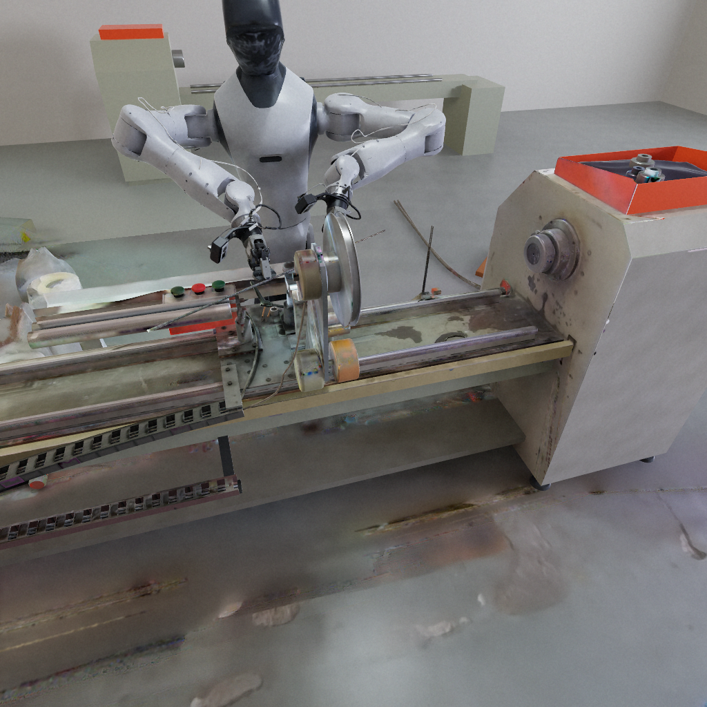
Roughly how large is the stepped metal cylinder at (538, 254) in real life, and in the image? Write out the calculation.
Actual size ~ 11.9 cm
Opposite edges: (538, 234), (538, 272)
Size in the image = 272 - 234 = 38 px
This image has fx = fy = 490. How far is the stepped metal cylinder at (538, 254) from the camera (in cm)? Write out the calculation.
Depth = focal length * actual size / size in the image = 490 * 11.9 / 38 = 153.4 cm
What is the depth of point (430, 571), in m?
1.719
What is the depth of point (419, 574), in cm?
170.9
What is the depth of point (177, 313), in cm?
131.5
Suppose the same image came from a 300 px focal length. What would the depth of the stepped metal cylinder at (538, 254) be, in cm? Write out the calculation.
Depth = focal length * actual size / size in the image = 300 * 11.9 / 38 = 93.9 cm
